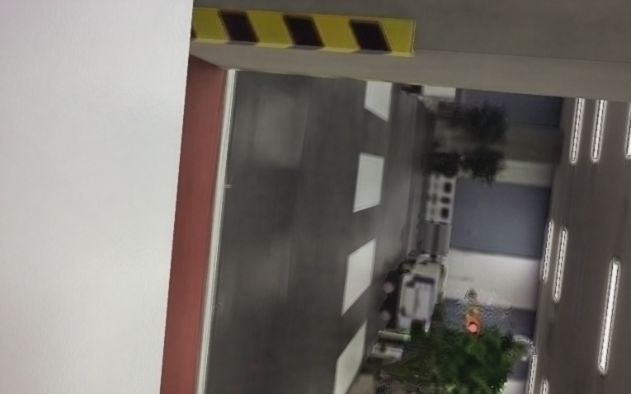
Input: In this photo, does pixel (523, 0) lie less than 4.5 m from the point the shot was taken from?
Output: yep
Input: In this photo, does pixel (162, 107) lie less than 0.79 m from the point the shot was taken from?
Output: yep
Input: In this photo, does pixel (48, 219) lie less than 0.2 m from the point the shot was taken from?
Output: nope
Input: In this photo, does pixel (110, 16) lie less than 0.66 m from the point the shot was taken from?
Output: yep
